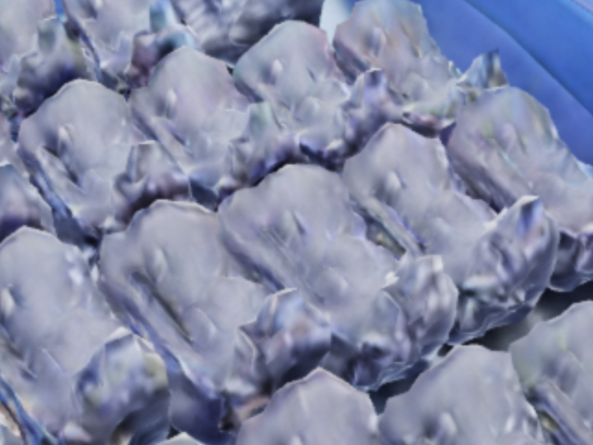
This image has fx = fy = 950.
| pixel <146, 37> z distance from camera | 0.298 m. |
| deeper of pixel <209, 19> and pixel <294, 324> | Pixel <209, 19>. |
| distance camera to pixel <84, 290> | 0.241 m. |
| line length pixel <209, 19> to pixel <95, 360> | 0.173 m. |
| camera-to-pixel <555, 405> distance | 0.230 m. |
